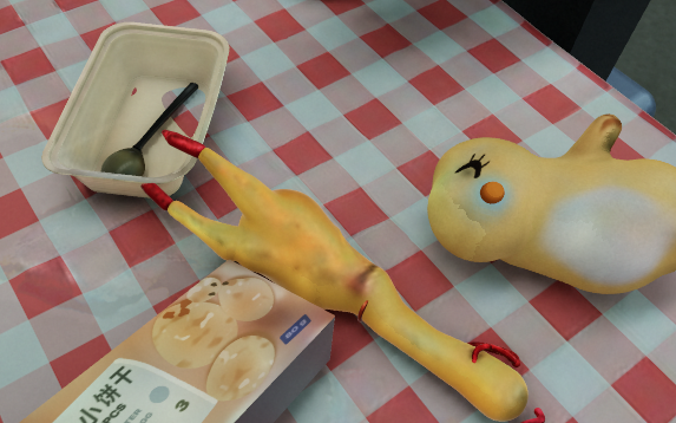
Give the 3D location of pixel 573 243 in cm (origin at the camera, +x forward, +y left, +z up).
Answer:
(43.2, -16.3, -2.2)

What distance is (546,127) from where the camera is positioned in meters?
0.595

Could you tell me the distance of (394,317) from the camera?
43.4cm

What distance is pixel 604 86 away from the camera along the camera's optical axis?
0.633 m

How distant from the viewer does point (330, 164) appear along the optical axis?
55.2cm

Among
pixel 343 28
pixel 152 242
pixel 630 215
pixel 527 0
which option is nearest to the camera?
pixel 630 215

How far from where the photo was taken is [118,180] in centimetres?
46.6

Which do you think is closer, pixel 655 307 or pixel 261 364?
pixel 261 364

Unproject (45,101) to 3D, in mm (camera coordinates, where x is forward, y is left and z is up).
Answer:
(577, 275, 104)

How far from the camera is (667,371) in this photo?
0.460 metres

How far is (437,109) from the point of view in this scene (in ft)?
1.969

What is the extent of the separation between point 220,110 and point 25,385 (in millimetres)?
284

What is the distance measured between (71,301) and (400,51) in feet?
1.302

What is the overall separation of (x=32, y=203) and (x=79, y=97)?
9.7 cm

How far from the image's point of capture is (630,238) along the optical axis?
16.47 inches

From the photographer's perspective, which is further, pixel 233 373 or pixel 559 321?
pixel 559 321

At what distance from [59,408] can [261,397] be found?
10.9cm
